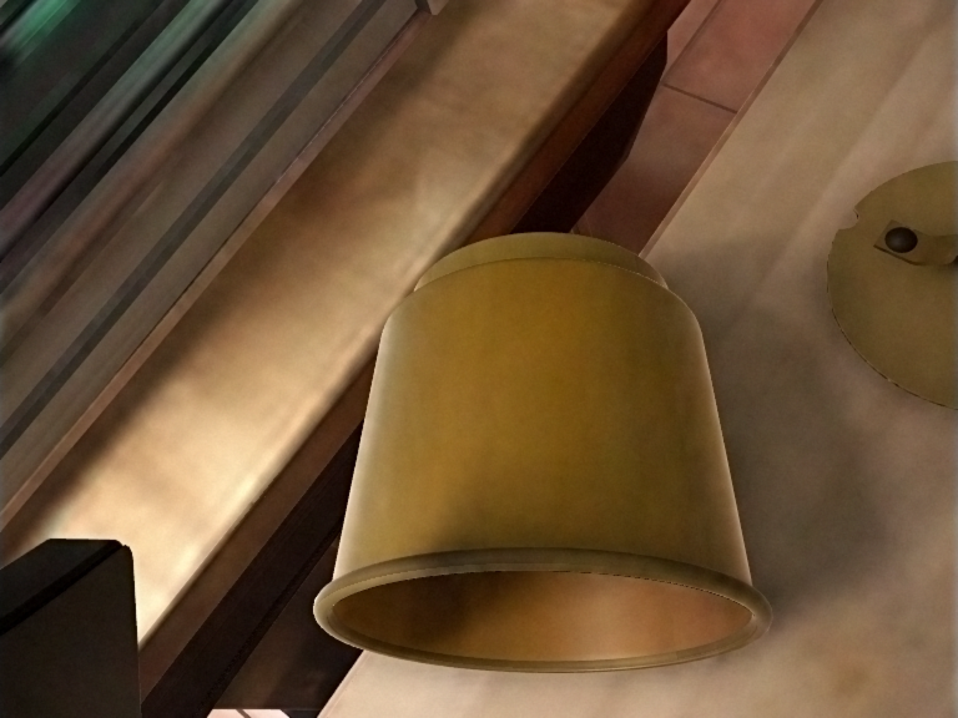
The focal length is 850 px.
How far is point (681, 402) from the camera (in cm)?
12.7
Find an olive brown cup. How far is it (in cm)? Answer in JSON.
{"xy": [522, 449], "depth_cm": 11.5}
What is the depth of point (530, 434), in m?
0.116
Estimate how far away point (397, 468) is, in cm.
12.2
